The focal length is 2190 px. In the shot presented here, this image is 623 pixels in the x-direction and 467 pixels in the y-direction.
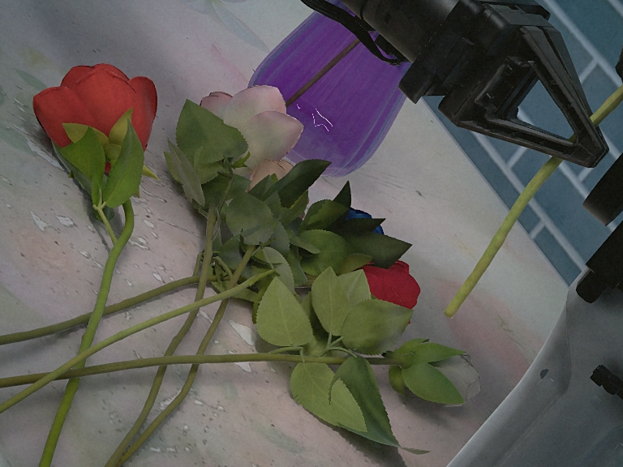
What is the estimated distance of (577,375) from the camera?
2.364 ft

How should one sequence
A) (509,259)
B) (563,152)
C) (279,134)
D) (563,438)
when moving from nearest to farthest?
(563,438) < (563,152) < (279,134) < (509,259)

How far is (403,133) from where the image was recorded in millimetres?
1763

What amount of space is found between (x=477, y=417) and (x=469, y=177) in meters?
0.39

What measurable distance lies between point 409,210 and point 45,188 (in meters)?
0.41

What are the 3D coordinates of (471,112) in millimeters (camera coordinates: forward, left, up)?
(1209, -88, 67)

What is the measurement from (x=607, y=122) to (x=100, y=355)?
2.280 ft

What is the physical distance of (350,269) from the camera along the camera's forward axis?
1397 mm

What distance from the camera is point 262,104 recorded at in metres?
1.46

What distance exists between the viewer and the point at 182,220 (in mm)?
1381

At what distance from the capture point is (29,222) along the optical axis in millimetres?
1255

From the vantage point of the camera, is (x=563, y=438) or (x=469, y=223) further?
(x=469, y=223)

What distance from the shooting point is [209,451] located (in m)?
1.18

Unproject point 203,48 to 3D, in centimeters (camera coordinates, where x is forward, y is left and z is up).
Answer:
(163.5, 8.1, 13.8)

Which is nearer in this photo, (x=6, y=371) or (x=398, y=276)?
(x=6, y=371)

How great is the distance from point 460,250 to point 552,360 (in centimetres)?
91.6

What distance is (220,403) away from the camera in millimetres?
1227

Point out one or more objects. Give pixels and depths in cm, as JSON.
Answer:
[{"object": "red rose", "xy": [121, 113], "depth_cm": 132.9}, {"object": "blue rose", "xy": [333, 237], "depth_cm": 140.6}]
